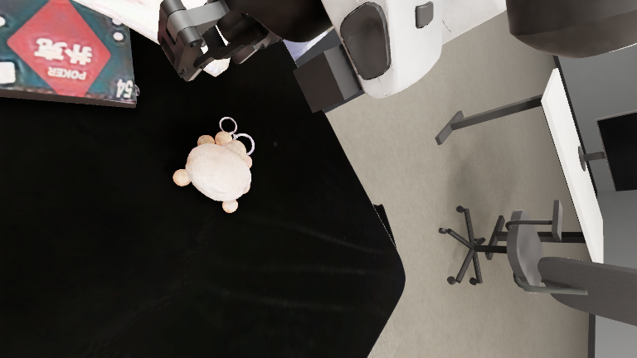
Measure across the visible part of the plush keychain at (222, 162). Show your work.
Actual size: about 6.5 cm
Edge pixels: (197, 146), (251, 181)
Size in pixels = sqrt((251 - 197)^2 + (181 - 146)^2) = 64 px
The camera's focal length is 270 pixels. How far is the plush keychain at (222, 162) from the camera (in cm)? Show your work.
Depth = focal length * actual size / size in pixels = 270 * 6.5 / 64 = 27.4 cm
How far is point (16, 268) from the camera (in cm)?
21.3
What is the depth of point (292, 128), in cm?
40.0
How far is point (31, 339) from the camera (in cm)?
21.3
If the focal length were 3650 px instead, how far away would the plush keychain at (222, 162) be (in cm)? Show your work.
Depth = focal length * actual size / size in pixels = 3650 * 6.5 / 64 = 370.7 cm
